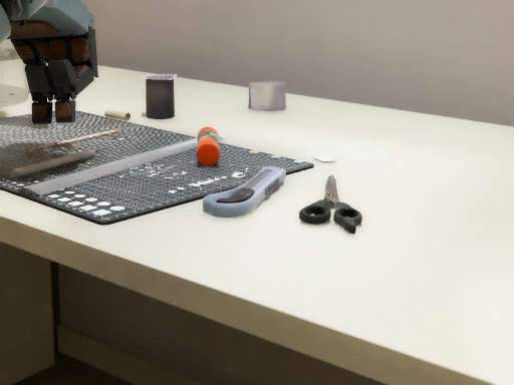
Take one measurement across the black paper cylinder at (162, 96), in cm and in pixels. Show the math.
Real span ≈ 4.0 cm
Opposite edges: (145, 96), (174, 96)
Span in pixels = 174 − 145 = 29 px
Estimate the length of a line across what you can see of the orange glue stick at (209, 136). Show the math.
Real span ≈ 2.3 cm
Opposite edges: (198, 136), (217, 136)
Span in pixels = 217 − 198 = 19 px
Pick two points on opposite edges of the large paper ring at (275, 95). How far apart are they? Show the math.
Real span ≈ 5.8 cm
Opposite edges: (248, 96), (286, 96)
Span in pixels = 286 − 248 = 38 px
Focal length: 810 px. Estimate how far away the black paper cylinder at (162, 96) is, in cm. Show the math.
Distance from the camera = focal length × real span / span in pixels = 810 × 4.0 / 29 = 111.7 cm
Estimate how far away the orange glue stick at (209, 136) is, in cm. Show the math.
Distance from the camera = focal length × real span / span in pixels = 810 × 2.3 / 19 = 98.1 cm
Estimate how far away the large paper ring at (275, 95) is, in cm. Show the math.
Distance from the camera = focal length × real span / span in pixels = 810 × 5.8 / 38 = 123.6 cm
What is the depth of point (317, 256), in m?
0.64
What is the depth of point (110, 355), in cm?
190.3
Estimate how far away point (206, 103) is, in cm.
128.3
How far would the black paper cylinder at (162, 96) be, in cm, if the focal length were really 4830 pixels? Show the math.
Distance from the camera = focal length × real span / span in pixels = 4830 × 4.0 / 29 = 666.2 cm
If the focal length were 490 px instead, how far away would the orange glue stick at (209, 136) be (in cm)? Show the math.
Distance from the camera = focal length × real span / span in pixels = 490 × 2.3 / 19 = 59.3 cm
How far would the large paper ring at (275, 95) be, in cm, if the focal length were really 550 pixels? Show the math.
Distance from the camera = focal length × real span / span in pixels = 550 × 5.8 / 38 = 83.9 cm
